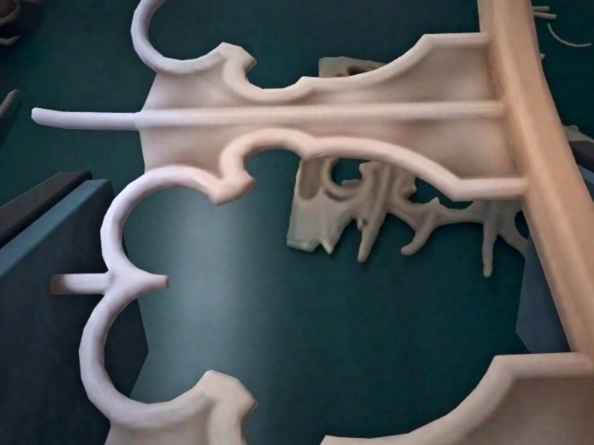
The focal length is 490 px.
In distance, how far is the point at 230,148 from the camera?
0.182 feet

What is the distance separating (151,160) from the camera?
55 mm

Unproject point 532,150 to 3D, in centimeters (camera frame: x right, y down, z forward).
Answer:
(2.5, -0.8, 5.1)

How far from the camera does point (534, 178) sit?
5.0cm

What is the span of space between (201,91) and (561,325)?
2.10 inches

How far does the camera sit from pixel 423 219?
0.485ft

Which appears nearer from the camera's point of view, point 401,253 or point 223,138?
point 223,138

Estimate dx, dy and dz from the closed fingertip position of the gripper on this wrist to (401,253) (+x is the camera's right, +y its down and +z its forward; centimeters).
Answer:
(2.7, 0.4, 7.3)

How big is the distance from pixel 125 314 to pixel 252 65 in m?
0.04

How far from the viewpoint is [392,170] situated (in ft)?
0.52

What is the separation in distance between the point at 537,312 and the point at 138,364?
57 mm

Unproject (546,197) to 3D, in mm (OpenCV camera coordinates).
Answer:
(25, -2, 48)

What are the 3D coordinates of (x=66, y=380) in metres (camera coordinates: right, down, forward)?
(-0.024, 0.016, 0.050)

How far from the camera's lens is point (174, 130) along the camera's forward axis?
5.7 centimetres

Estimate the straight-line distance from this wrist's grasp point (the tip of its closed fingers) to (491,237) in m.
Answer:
0.09

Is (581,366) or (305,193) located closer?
(581,366)

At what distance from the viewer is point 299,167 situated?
163mm

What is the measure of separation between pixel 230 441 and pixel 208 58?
0.145ft

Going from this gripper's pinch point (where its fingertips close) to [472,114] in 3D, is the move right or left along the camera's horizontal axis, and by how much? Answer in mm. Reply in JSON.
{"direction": "right", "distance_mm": 16}

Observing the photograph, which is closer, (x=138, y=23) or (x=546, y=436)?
(x=546, y=436)

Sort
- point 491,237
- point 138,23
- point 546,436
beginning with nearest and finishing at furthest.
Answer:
point 546,436
point 138,23
point 491,237

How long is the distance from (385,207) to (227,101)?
0.10 metres

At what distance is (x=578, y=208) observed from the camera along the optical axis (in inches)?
1.84

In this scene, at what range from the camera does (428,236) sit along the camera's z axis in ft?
0.48

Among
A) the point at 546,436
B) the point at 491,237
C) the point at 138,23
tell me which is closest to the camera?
the point at 546,436

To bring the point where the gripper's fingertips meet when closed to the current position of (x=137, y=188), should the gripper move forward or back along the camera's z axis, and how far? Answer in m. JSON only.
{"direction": "back", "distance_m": 0.017}
